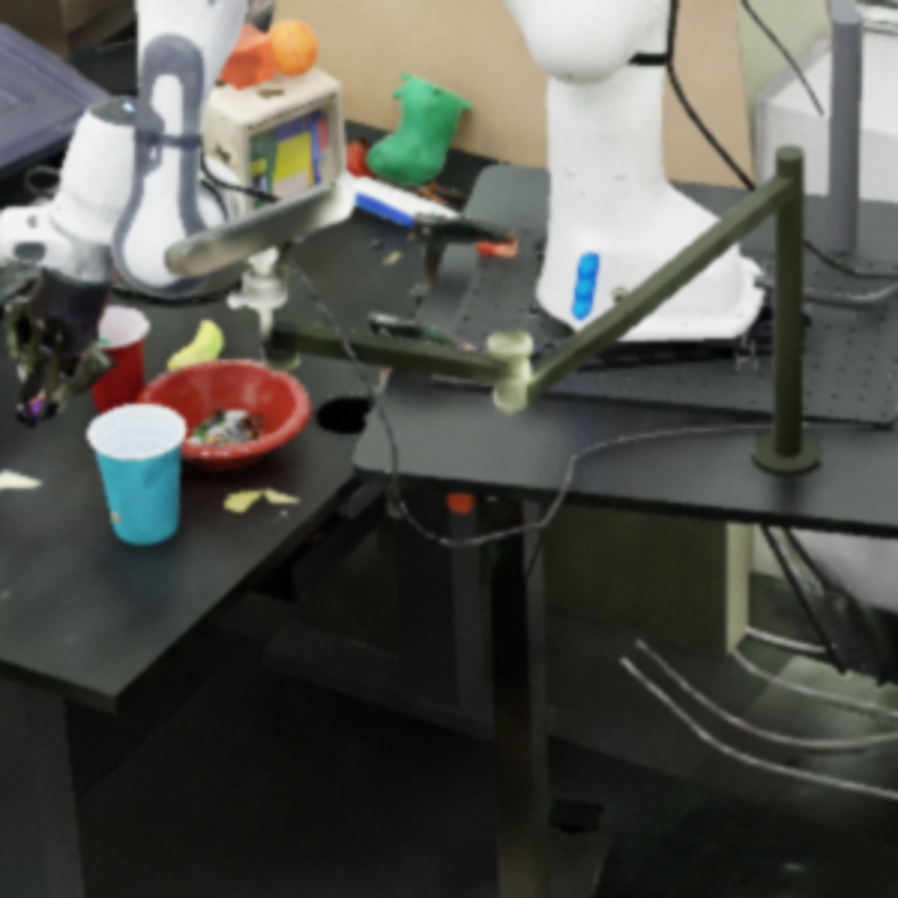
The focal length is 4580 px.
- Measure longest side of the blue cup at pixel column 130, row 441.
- About 0.14 metres
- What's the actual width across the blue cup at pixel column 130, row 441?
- About 0.08 metres
